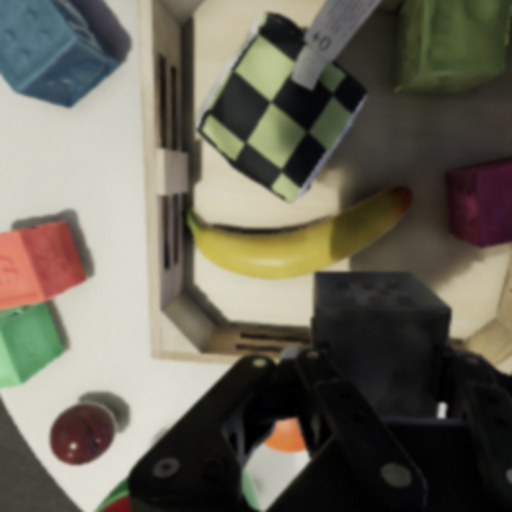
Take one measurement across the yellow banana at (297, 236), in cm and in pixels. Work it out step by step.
True span ≈ 14.9 cm
Edges: (197, 247), (390, 227)
Span in the image = √((390 − 197)² + (247 − 227)²) = 194 px
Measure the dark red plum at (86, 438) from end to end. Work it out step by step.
True span ≈ 5.4 cm
Edges: (60, 412), (103, 455)
Span in the image = √((103 − 60)² + (455 − 412)²) = 61 px
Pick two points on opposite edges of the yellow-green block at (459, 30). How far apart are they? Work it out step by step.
True span ≈ 7.3 cm
Edges: (399, 30), (508, 30)
Span in the image = 508 − 399 = 109 px
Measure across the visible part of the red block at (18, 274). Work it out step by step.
True span ≈ 5.4 cm
Edges: (10, 230), (25, 304)
Span in the image = √((25 − 10)² + (304 − 230)²) = 76 px
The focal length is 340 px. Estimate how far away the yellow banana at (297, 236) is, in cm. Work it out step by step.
Distance from the camera = focal length × true span / span in the image = 340 × 14.9 / 194 = 26.1 cm
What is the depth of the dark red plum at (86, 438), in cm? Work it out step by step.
Distance from the camera = focal length × true span / span in the image = 340 × 5.4 / 61 = 30.1 cm
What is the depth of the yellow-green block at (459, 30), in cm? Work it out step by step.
Distance from the camera = focal length × true span / span in the image = 340 × 7.3 / 109 = 22.8 cm
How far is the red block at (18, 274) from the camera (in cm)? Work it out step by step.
Distance from the camera = focal length × true span / span in the image = 340 × 5.4 / 76 = 24.2 cm
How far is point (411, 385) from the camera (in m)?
0.145
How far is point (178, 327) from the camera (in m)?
0.262
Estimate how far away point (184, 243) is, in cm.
29.2
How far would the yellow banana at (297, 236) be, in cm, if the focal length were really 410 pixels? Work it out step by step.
Distance from the camera = focal length × true span / span in the image = 410 × 14.9 / 194 = 31.5 cm
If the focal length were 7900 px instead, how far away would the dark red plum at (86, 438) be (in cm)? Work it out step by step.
Distance from the camera = focal length × true span / span in the image = 7900 × 5.4 / 61 = 699.3 cm
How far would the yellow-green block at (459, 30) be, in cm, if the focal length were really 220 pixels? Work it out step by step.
Distance from the camera = focal length × true span / span in the image = 220 × 7.3 / 109 = 14.7 cm
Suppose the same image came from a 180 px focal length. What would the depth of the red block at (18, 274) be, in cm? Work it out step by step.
Distance from the camera = focal length × true span / span in the image = 180 × 5.4 / 76 = 12.8 cm
